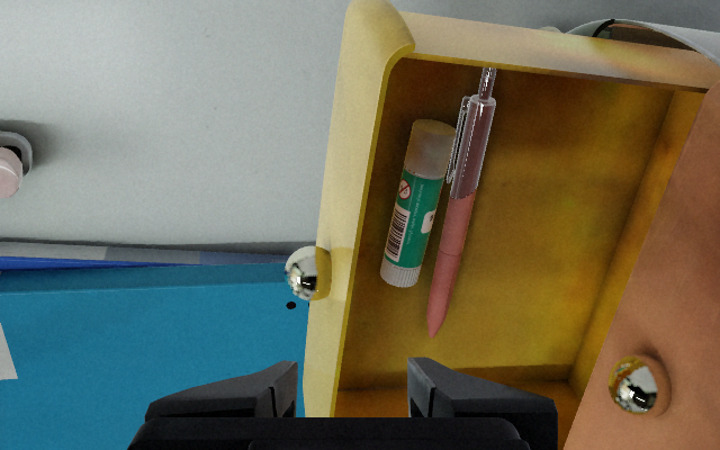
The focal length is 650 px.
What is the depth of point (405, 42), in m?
0.20
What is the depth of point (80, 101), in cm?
36.3
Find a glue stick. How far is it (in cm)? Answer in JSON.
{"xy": [401, 271], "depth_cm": 31.4}
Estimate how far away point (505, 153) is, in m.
0.31
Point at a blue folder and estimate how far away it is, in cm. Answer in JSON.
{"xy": [106, 257], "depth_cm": 39.9}
